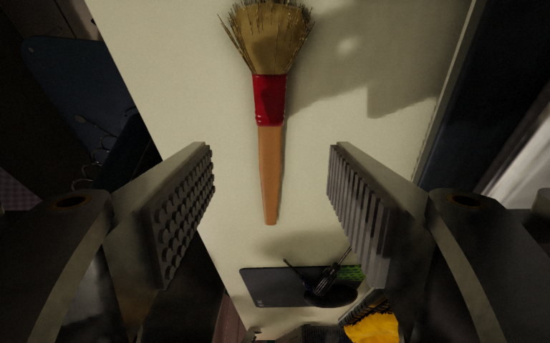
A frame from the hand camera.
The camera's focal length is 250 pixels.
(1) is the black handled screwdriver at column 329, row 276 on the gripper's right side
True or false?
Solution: true
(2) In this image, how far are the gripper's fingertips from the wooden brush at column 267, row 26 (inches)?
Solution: 2.5in
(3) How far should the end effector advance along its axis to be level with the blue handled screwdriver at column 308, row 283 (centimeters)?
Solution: 20.9cm
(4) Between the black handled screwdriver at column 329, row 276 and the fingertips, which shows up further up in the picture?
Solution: the fingertips
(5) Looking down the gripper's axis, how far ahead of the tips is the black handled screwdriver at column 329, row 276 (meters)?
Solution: 0.180m
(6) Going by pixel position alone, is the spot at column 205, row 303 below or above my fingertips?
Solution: below
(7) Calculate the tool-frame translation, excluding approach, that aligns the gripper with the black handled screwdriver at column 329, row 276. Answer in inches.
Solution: right by 3.1in, down by 8.8in
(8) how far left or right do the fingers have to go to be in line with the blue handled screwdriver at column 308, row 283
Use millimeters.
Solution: right by 56mm
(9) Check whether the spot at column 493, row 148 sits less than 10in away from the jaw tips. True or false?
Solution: true
